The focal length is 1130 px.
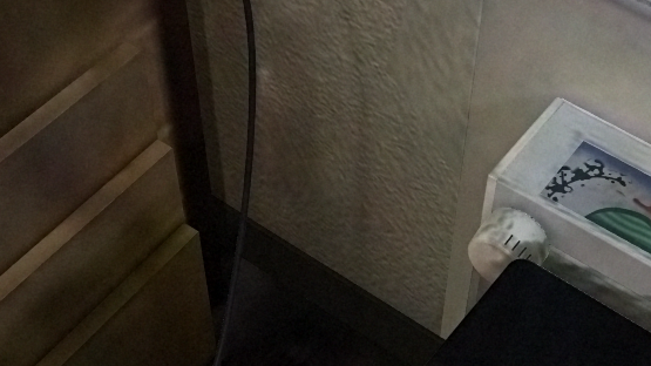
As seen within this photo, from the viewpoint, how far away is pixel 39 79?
111.6cm

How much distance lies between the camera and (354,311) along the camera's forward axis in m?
1.552

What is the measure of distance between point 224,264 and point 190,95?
1.279 feet

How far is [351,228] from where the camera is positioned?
1.430 meters

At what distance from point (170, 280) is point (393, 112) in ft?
1.136

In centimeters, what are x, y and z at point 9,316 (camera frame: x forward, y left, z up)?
(117.2, 30.5, -12.9)

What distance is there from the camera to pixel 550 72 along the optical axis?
3.333ft

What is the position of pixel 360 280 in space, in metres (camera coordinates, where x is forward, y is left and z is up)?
(1.502, -0.047, -0.129)

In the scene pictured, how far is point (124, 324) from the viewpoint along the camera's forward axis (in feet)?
4.330

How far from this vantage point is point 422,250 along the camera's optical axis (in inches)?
53.34

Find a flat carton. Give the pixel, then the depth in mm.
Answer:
(58, 150), 1145 mm

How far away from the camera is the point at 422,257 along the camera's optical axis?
1.365 metres

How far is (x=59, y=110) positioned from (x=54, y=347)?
0.283 meters

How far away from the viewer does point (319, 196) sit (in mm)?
1429
